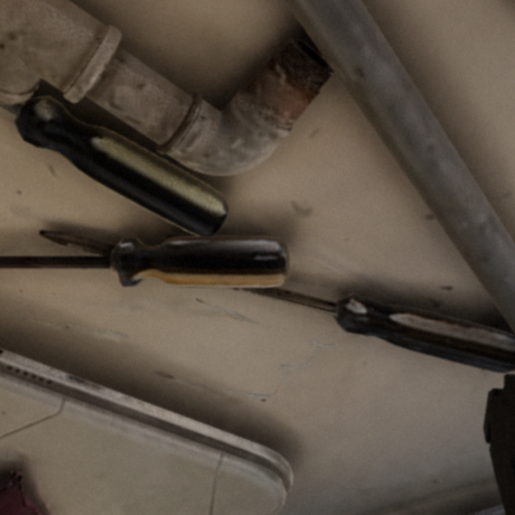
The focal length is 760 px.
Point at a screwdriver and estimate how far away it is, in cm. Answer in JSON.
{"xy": [169, 193], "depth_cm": 30.7}
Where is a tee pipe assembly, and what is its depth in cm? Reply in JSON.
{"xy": [37, 33], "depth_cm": 25.5}
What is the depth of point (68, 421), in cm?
37.5
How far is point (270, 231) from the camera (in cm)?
34.3
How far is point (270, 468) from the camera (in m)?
0.415
